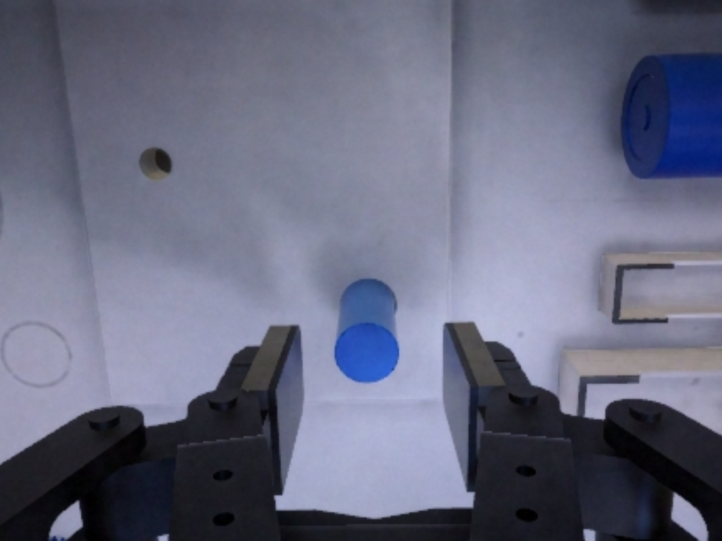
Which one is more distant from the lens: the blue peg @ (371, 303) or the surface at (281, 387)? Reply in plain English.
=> Looks like the blue peg @ (371, 303).
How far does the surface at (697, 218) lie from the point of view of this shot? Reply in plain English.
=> Depth: 20 centimeters.
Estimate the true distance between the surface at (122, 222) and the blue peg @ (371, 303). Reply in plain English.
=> The distance is about 8 centimeters.
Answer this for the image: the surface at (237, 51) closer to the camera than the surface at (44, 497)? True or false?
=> false
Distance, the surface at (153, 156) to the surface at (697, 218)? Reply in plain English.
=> roughly 17 centimeters
